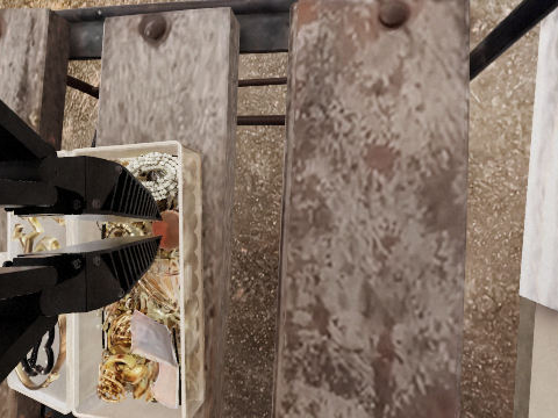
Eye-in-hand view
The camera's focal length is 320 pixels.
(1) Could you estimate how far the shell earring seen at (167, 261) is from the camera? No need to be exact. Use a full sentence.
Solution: From where the picture was taken, the shell earring seen at (167, 261) is about 7 inches away.
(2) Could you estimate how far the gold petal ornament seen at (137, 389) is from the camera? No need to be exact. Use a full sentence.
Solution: From where the picture was taken, the gold petal ornament seen at (137, 389) is about 7 inches away.
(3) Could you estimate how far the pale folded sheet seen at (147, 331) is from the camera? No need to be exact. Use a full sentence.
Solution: From where the picture was taken, the pale folded sheet seen at (147, 331) is about 7 inches away.
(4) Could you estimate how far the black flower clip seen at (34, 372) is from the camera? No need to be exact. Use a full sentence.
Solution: From where the picture was taken, the black flower clip seen at (34, 372) is about 8 inches away.
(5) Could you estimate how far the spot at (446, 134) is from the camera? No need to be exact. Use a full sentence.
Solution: From where the picture was taken, the spot at (446, 134) is about 7 inches away.
